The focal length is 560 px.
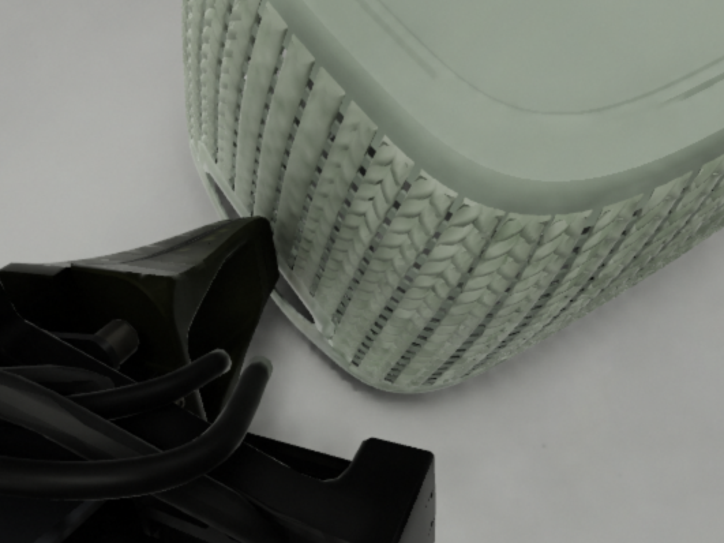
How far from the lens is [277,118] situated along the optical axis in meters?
0.13

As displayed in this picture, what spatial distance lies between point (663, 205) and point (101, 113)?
0.676 ft

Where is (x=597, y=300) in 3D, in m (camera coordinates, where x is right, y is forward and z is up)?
(0.058, 0.159, -0.009)

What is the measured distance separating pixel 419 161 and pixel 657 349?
0.540 feet

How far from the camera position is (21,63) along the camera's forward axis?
0.23 metres

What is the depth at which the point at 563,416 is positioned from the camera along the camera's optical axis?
0.711 ft

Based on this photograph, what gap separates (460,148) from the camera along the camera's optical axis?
0.11 metres

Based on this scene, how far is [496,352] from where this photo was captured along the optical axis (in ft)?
0.54

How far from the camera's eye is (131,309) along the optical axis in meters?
0.10

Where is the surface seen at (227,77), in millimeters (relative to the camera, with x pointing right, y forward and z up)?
(-35, 143, 48)

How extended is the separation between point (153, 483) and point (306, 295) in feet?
0.38

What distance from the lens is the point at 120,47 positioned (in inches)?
9.54

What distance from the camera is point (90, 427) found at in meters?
0.06

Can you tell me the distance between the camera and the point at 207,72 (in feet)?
0.49

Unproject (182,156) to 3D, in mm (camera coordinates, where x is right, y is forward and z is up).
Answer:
(-77, 229, 47)
